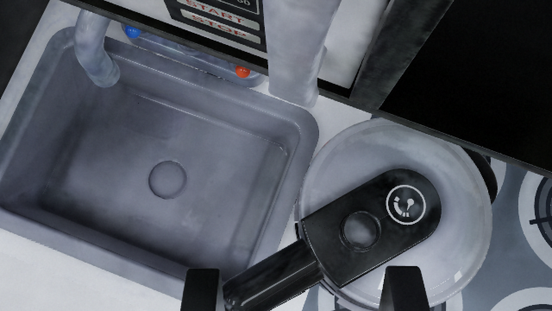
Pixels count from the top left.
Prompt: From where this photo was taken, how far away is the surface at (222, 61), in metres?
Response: ~0.436 m

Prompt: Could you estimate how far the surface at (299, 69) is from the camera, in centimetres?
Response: ~15.0 cm

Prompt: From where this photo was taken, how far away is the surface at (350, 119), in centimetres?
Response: ~45.2 cm

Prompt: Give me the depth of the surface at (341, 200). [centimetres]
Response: ~33.0 cm

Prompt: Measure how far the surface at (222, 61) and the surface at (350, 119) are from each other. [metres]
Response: ~0.121 m

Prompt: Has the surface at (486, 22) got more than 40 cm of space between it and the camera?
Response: No

